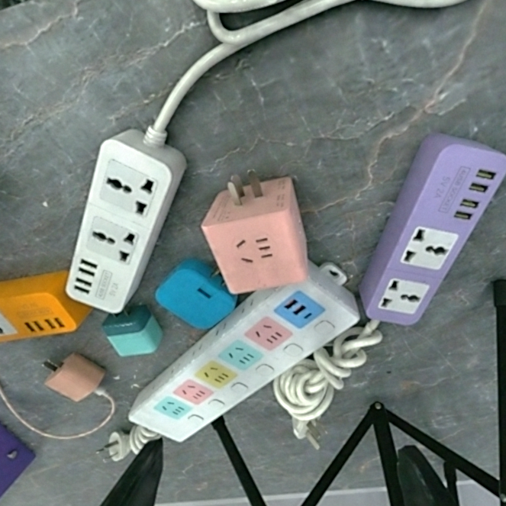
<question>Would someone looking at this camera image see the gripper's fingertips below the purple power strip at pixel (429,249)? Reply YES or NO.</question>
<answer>YES.</answer>
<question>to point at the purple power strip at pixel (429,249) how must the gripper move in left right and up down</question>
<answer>Right 11.4 cm; up 6.4 cm.</answer>
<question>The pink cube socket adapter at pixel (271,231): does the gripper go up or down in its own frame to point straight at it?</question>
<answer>Up.</answer>
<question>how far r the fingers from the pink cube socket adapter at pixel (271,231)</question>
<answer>11.9 cm.</answer>
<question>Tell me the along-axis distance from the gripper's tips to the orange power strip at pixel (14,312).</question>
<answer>15.7 cm.</answer>
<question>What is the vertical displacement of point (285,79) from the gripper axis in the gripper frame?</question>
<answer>Up 18.4 cm.</answer>
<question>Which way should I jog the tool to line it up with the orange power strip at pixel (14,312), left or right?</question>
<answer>Left.</answer>
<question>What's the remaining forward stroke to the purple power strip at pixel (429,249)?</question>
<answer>12.4 cm.</answer>
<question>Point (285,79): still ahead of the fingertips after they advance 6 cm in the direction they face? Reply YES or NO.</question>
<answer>YES.</answer>
